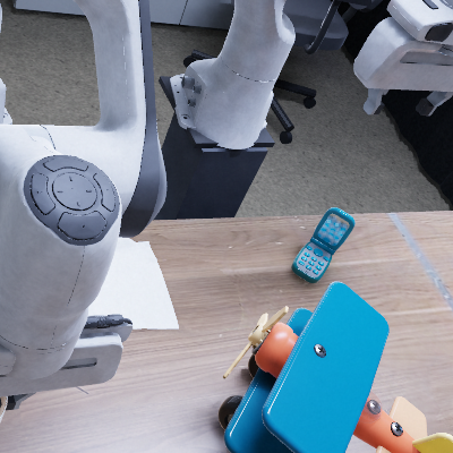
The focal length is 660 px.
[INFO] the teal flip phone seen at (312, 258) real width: 4 centimeters.
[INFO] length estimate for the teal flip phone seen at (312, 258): 12 centimeters.
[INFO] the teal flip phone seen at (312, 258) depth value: 106 centimeters.
